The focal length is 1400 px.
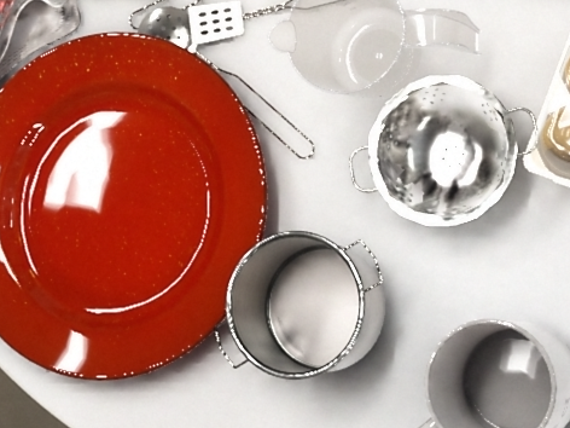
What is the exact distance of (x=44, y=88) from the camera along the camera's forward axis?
1.07 m

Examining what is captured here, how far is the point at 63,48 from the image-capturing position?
1057mm

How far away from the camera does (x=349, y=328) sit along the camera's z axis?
3.221ft

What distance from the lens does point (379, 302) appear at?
3.152 feet

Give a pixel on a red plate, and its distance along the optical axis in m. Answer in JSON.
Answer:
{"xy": [132, 278], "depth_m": 1.042}

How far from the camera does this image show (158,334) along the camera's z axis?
3.327 ft

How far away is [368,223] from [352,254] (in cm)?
3.6

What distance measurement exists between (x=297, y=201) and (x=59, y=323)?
0.20 m

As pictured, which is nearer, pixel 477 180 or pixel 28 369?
pixel 477 180

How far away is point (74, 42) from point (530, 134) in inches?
13.82

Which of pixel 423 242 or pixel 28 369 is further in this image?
pixel 28 369

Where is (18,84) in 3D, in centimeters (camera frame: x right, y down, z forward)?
(-20.4, -10.0, 106.9)

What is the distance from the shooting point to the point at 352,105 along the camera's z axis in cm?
99.8

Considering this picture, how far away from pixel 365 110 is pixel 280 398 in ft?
0.70

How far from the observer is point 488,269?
95.4 cm

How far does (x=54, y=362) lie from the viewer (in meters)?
1.03

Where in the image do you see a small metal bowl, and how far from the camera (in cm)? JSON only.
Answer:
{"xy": [449, 122], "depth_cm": 96.3}

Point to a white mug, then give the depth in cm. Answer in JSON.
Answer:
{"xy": [524, 395], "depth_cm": 93.1}

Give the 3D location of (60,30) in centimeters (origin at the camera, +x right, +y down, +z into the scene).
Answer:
(-17.4, -14.2, 108.2)

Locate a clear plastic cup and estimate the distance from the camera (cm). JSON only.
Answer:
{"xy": [352, 36], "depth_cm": 100.0}
